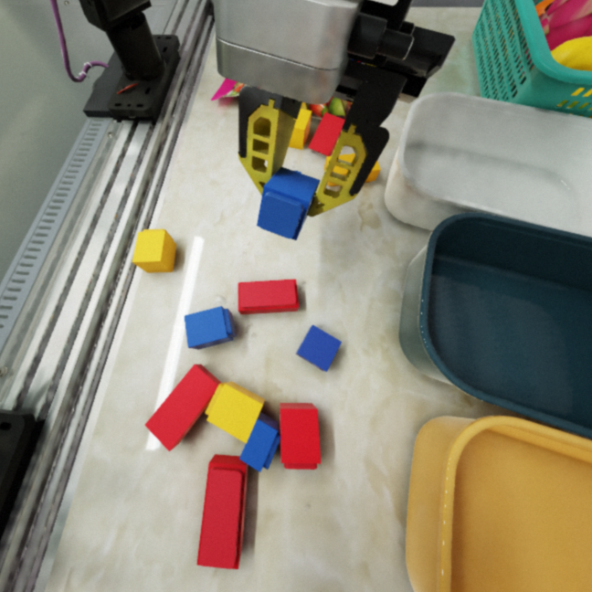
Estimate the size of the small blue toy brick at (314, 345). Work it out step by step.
Real span ≈ 3.3 cm
Endpoints: (303, 339), (334, 357)
Span in the image = √((334 - 303)² + (357 - 339)²) = 36 px
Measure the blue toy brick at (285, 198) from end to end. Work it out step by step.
Real span ≈ 5.0 cm
Endpoints: (273, 232), (296, 171)
Span in the image = √((296 - 273)² + (232 - 171)²) = 65 px
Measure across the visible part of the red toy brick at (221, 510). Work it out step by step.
Real span ≈ 3.3 cm
Endpoints: (203, 509), (244, 513)
Span in the image = √((244 - 203)² + (513 - 509)²) = 41 px
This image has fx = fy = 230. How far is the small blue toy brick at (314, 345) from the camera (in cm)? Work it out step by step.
Distance = focal length × real span / span in the image = 230 × 3.3 / 36 = 21.1 cm
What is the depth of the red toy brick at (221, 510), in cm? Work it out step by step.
Distance = focal length × real span / span in the image = 230 × 3.3 / 41 = 18.5 cm
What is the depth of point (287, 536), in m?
0.191
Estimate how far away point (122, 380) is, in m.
0.238
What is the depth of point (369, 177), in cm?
30.3
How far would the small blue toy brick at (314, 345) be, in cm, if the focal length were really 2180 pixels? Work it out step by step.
Distance = focal length × real span / span in the image = 2180 × 3.3 / 36 = 199.8 cm
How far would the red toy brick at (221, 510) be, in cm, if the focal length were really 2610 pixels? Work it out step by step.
Distance = focal length × real span / span in the image = 2610 × 3.3 / 41 = 210.1 cm
